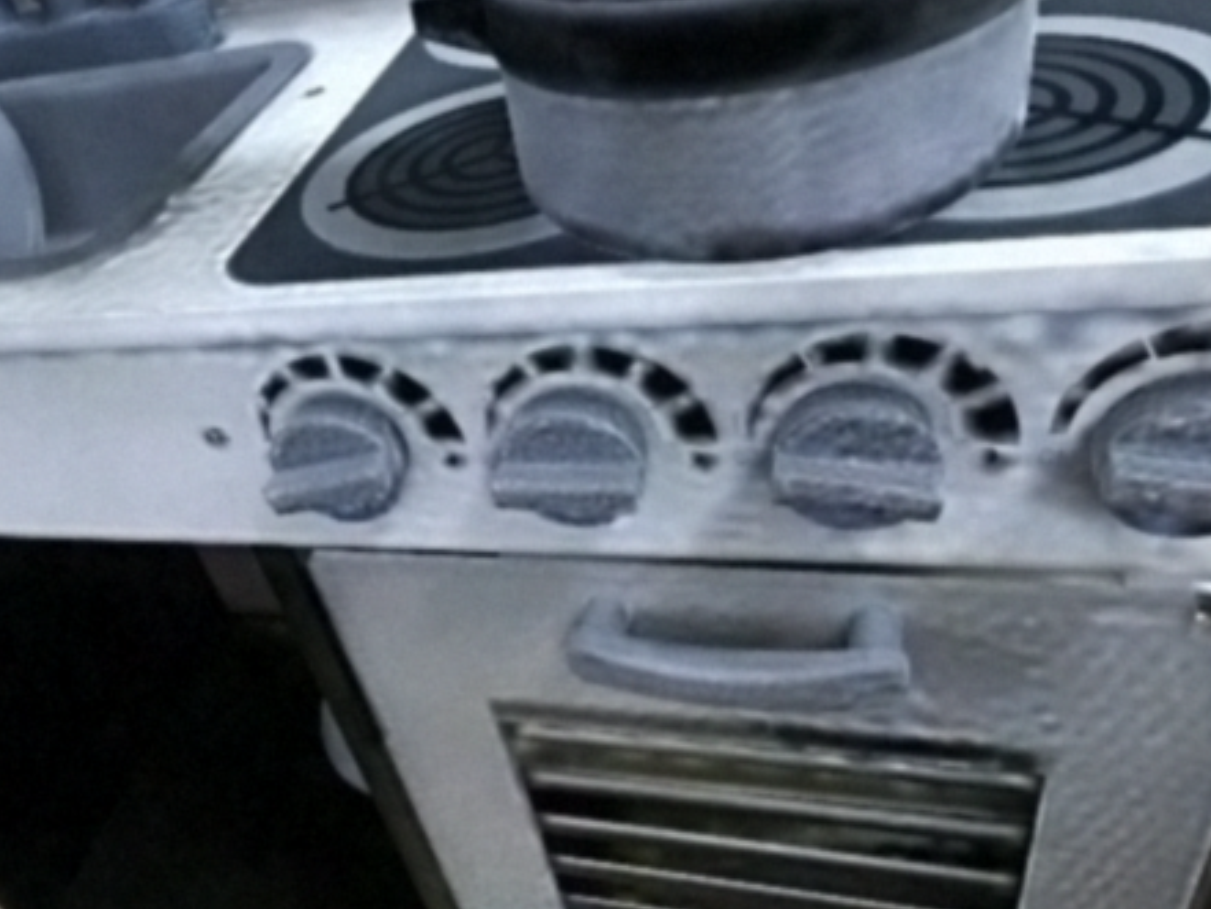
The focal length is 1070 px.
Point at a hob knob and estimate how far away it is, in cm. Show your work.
Pixel: (550, 446)
Opposite edges: (502, 440), (645, 475)
Size in the image = √((645 - 502)² + (475 - 440)²) = 147 px
True size ≈ 3.8 cm
Depth = focal length · true size / size in the image = 1070 · 3.8 / 147 = 27.7 cm
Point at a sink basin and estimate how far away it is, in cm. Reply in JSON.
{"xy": [122, 119], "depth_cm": 46.7}
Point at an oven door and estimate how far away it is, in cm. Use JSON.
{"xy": [783, 852], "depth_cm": 42.2}
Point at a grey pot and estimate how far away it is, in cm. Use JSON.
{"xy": [904, 91], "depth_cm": 20.7}
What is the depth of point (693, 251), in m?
0.231
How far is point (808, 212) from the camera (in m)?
0.220
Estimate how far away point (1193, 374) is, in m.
0.234
